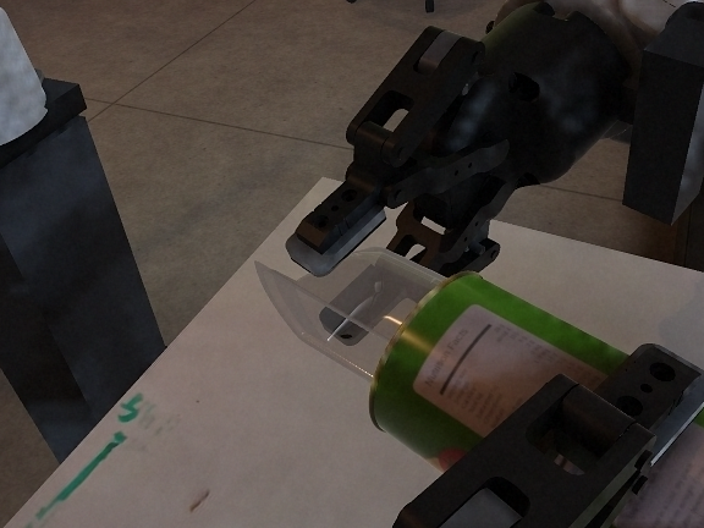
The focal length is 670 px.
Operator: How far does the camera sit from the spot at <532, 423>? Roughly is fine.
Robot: about 15 cm
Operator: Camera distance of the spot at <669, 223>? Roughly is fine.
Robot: about 32 cm
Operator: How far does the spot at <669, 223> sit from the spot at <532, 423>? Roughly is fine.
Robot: about 21 cm
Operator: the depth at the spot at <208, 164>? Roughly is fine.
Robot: about 201 cm
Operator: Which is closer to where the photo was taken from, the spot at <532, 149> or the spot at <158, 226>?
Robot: the spot at <532, 149>
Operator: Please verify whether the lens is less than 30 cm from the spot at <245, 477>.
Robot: nope
